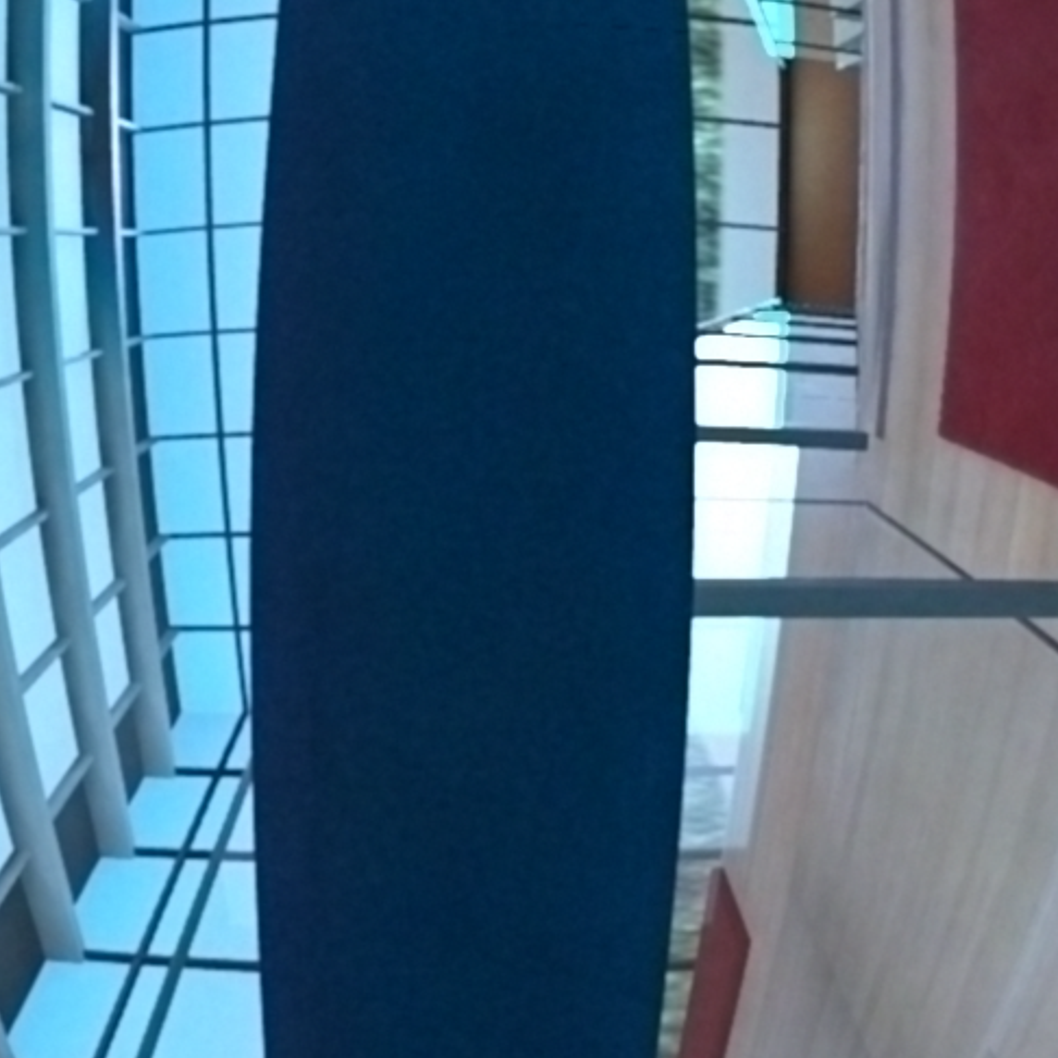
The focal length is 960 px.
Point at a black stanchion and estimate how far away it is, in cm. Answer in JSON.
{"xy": [406, 1037], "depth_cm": 10.6}
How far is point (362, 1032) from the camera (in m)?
0.106
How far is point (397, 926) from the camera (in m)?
0.104
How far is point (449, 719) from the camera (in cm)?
10.2
